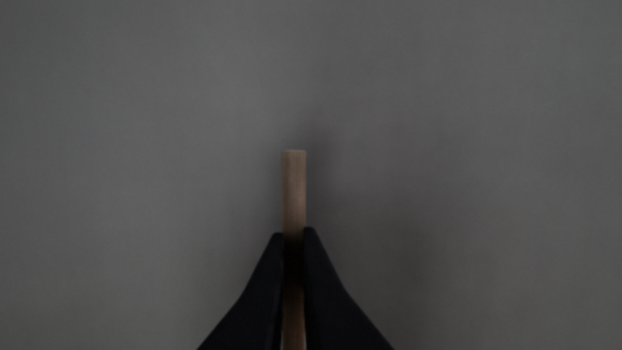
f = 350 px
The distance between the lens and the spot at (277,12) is 14 cm.
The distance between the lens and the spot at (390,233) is 15 cm.
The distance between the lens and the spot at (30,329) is 15 cm.
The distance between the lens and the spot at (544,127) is 15 cm.
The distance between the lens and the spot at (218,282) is 15 cm.
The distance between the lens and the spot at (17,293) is 15 cm.
